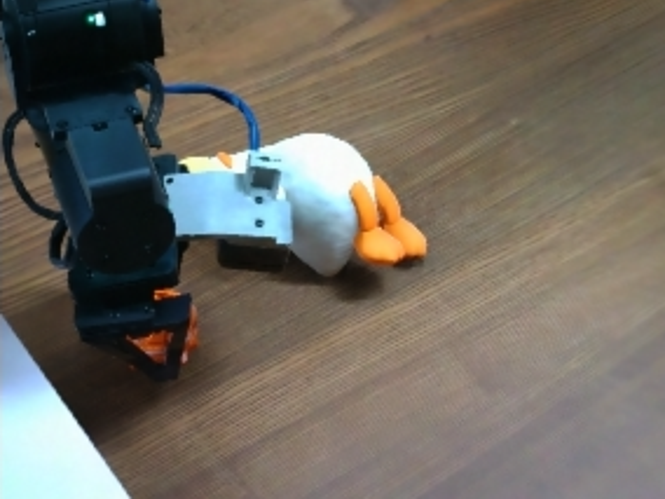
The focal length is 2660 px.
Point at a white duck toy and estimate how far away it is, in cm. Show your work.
Pixel: (343, 200)
Opposite edges: (323, 134), (362, 257)
Apparent size = √((362 - 323)² + (257 - 134)²) = 129 px
Real size ≈ 8.5 cm
Depth = focal length · real size / apparent size = 2660 · 8.5 / 129 = 175.3 cm
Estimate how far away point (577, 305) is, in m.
1.724
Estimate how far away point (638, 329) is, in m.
1.712
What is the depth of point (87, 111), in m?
1.488
